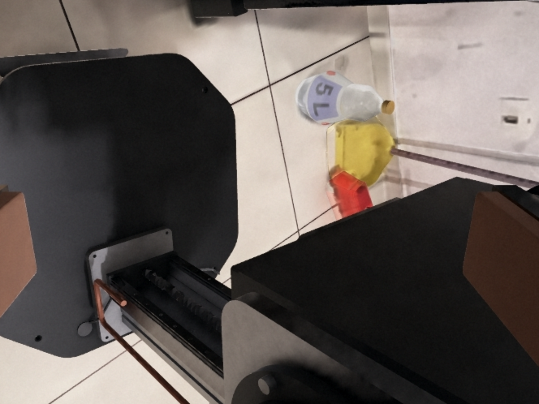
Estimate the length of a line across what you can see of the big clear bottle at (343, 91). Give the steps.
Physical size: about 13.3 cm
Opposite edges: (342, 74), (346, 119)
Apparent size = sqrt((346 - 342)^2 + (119 - 74)^2) = 45 px
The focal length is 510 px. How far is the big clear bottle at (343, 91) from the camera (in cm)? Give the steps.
Depth = focal length * physical size / apparent size = 510 * 13.3 / 45 = 150.7 cm
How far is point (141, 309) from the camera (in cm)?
81.4
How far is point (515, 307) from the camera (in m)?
0.070
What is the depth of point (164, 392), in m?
1.571
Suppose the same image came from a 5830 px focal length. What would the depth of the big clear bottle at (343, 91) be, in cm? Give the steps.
Depth = focal length * physical size / apparent size = 5830 * 13.3 / 45 = 1723.1 cm
